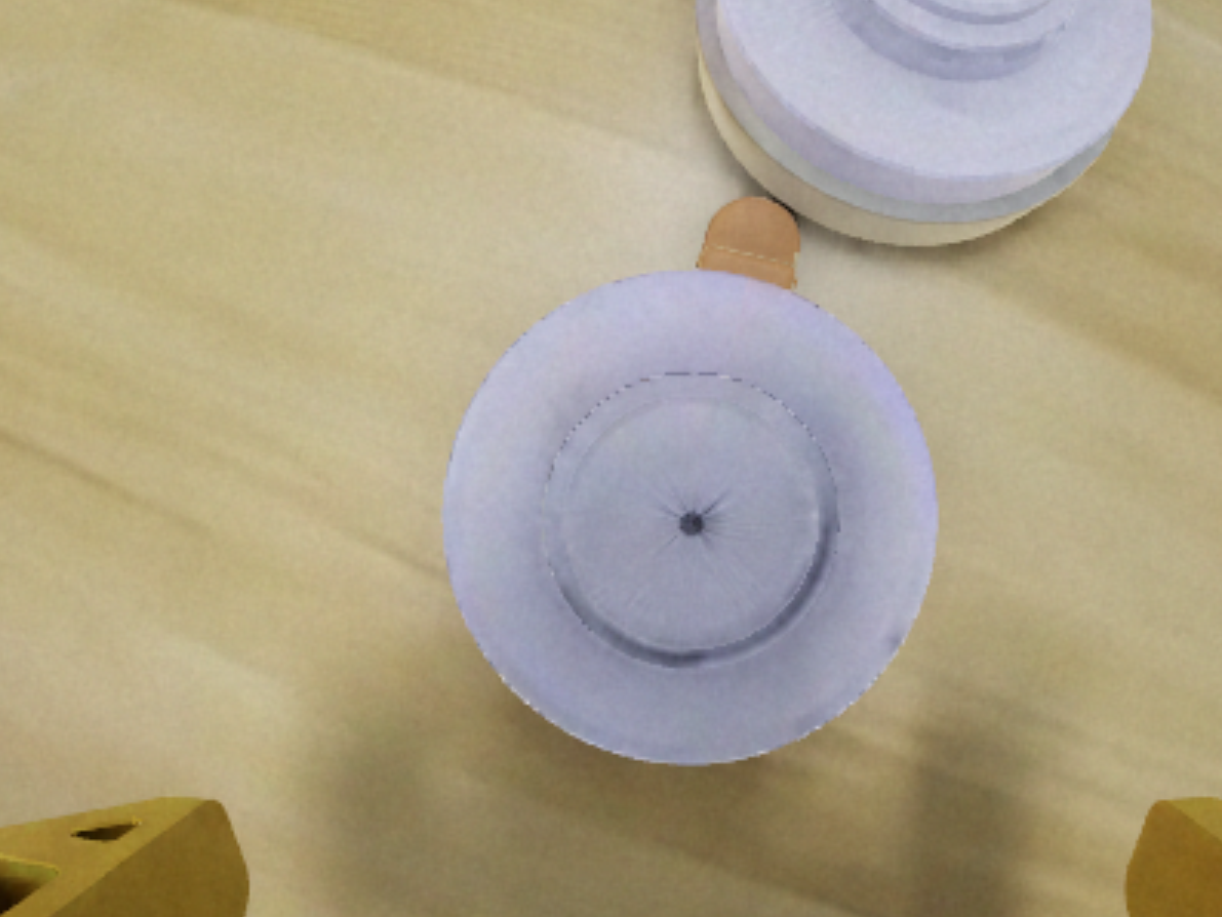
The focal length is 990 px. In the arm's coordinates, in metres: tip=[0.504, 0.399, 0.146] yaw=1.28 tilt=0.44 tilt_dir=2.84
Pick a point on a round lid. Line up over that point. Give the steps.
Round lid: pixel (906, 10)
Spot straight below the gripper: (680, 712)
Error right in the image ≈ 0.037 m
Error up in the image ≈ 0.111 m
Image right, in the arm's axes = (cos(yaw), sin(yaw)) = (cos(1.28), sin(1.28)) = (0.287, 0.958)
Image up, in the arm's axes = (-sin(yaw), cos(yaw)) = (-0.958, 0.287)
Move = error right × image right + error up × image up = 0.037 × (0.287, 0.958) + 0.111 × (-0.958, 0.287) = (-0.096, 0.067) m
Goal = tip + move = (0.504, 0.399) + (-0.096, 0.067) = (0.408, 0.466) m
Length of the move = √((-0.096)² + 0.067²) = 0.117 m
Lined up before the move (within 0.02 m)? 0.117 ≥ 0.02, so no
